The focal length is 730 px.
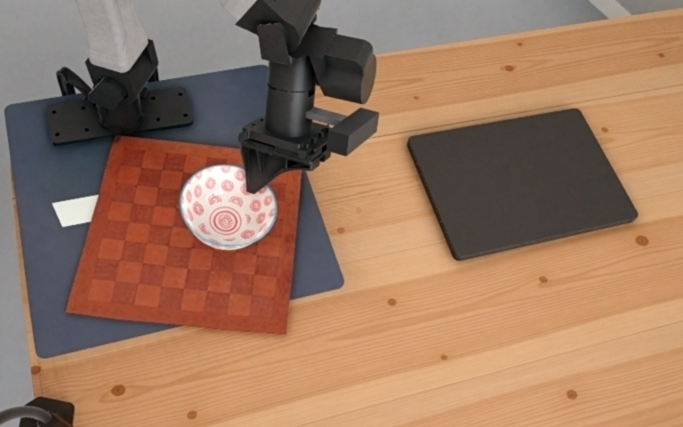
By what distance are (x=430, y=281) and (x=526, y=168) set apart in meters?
0.248

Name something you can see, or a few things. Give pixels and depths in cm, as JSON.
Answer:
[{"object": "white bowl", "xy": [235, 224], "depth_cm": 94.3}, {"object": "laptop", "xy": [527, 173], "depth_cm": 110.1}]

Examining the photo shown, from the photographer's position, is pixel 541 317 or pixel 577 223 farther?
pixel 577 223

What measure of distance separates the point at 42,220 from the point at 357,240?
0.423m

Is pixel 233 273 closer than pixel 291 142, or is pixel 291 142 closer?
pixel 291 142

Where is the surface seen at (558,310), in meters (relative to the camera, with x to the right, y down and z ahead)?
(0.301, 0.134, 1.008)

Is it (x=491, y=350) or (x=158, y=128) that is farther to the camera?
(x=158, y=128)

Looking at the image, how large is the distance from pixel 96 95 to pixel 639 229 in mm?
806

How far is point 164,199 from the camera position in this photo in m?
1.004

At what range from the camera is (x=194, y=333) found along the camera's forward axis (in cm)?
91.8

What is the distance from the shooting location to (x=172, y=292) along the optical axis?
937 millimetres

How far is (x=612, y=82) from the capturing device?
1245 millimetres

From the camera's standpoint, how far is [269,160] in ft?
2.961

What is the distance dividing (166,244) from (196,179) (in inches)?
4.47

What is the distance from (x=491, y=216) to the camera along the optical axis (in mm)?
1053

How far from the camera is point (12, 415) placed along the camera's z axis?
0.657 meters

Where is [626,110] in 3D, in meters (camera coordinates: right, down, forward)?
(0.476, -0.172, 1.216)

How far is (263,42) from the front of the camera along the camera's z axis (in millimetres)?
775
